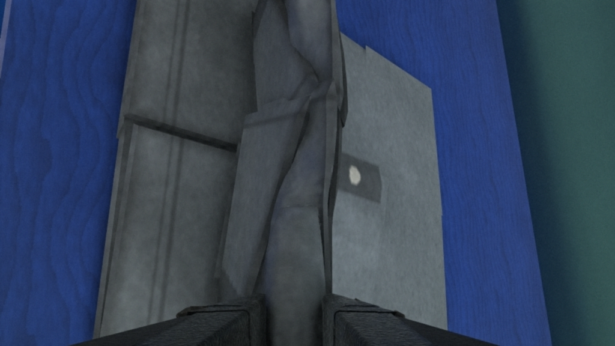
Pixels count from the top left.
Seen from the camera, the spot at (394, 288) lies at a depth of 22.6cm.
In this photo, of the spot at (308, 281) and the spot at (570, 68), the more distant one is the spot at (570, 68).
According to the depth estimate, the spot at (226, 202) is 18.0cm from the camera.
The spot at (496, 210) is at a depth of 37.4cm.
